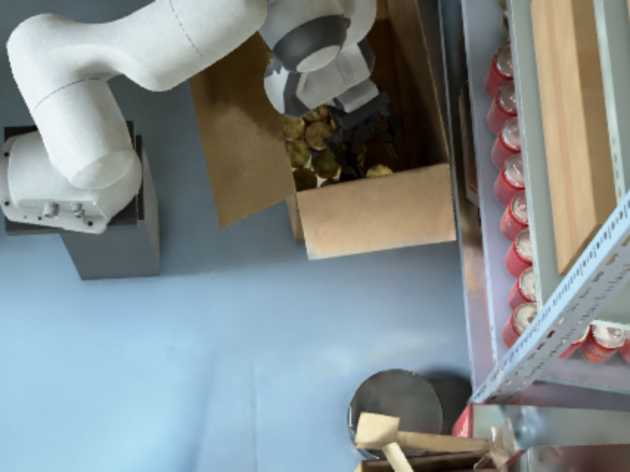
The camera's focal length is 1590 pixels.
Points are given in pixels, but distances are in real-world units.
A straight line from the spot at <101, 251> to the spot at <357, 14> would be 0.68 m long.
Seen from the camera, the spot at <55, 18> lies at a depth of 2.14 m.
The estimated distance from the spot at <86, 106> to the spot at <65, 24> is 0.12 m.
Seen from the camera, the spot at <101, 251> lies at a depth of 2.65 m.
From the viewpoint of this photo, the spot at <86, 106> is 2.10 m away.
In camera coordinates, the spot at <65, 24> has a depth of 2.13 m.
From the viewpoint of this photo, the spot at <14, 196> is 2.42 m away.
